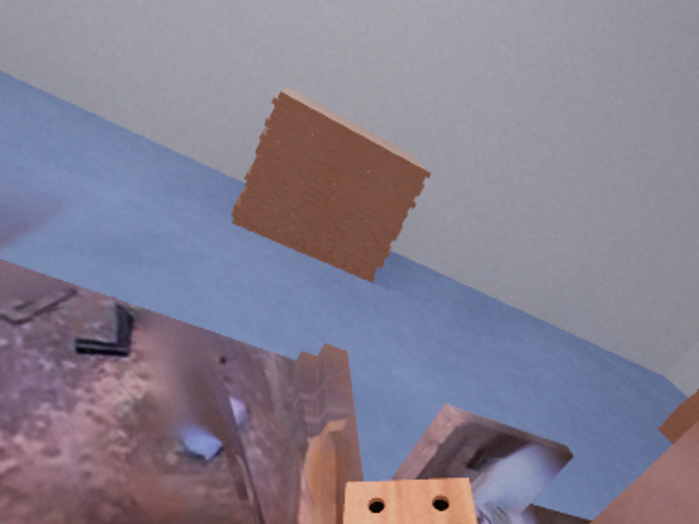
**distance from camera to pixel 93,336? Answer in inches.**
31.9 inches

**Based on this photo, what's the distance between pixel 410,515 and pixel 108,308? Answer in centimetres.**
91.2 centimetres

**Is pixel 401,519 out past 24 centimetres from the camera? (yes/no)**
No

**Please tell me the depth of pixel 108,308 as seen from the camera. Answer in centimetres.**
89.9 centimetres

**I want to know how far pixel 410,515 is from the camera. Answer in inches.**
5.0 inches

